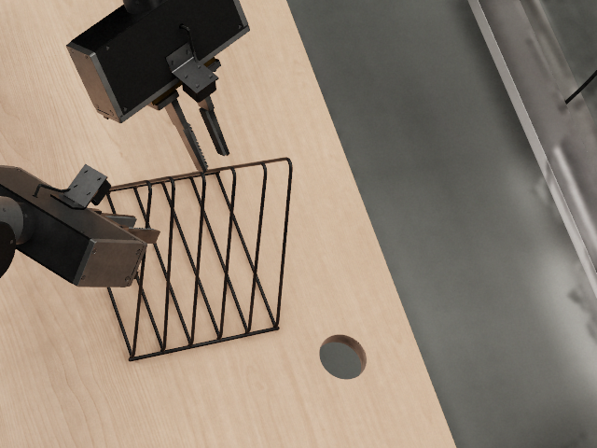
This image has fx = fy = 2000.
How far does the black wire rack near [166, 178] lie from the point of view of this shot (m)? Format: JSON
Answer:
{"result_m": 1.88}
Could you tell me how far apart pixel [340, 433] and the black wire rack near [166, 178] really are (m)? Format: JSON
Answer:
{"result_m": 0.32}
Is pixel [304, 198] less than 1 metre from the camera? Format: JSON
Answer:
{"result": false}
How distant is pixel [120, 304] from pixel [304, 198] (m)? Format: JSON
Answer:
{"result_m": 0.25}
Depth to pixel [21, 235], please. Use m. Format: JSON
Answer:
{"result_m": 1.69}
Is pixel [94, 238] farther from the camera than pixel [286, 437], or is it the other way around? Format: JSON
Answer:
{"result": "pixel [286, 437]"}
